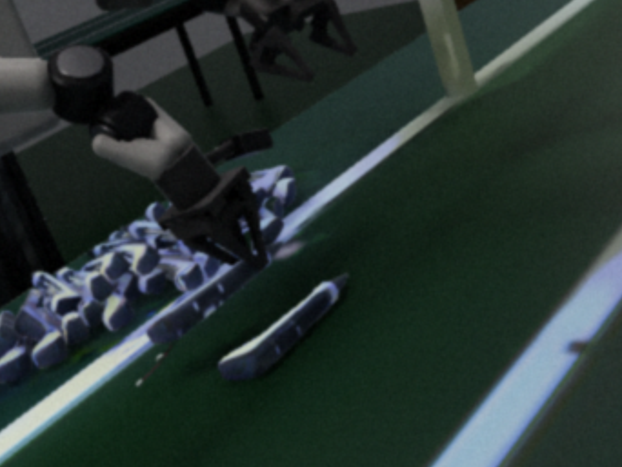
Question: Where along the depth axis is the point at [257, 177], counting from the camera in cm? Just the number.
Answer: 131.1

Question: How much distance separates the camera from the pen housing @ [270, 346] in cm? Just the number.
Answer: 84.1

Question: So how far away from us is the point at [335, 20] in this picture in cm? Just the number.
Answer: 118.6

Question: Depth to the point at [111, 318], please. Give it in cm. Just the number.
Answer: 100.6

Question: Give me the depth of the point at [0, 84]. Give it in cm. Just the number.
Answer: 84.4

Question: So how far away from us is the point at [19, 249] in this picture in cm? Just the number.
Answer: 132.8

Question: Checking: how far is the point at [300, 13] from my camera right now in cm? Just the number.
Answer: 115.9

